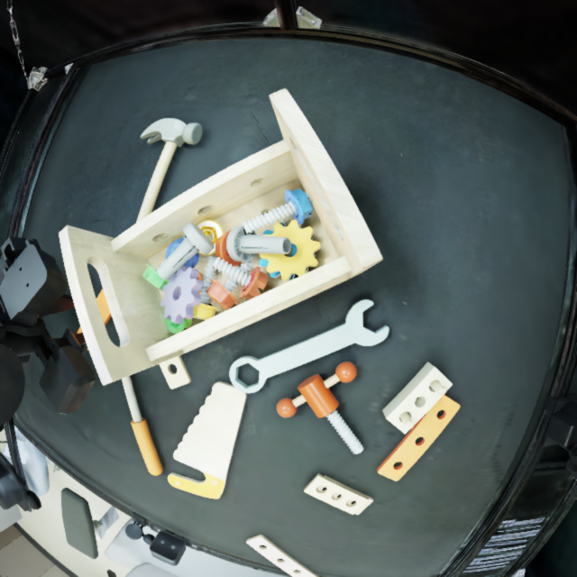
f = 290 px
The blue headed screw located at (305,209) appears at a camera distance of 241 mm.
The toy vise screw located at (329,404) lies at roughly 249 mm from the camera.
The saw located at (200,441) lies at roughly 285 mm from the camera.
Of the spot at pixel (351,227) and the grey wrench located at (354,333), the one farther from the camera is the grey wrench located at (354,333).
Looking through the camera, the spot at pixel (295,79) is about 280 mm away.
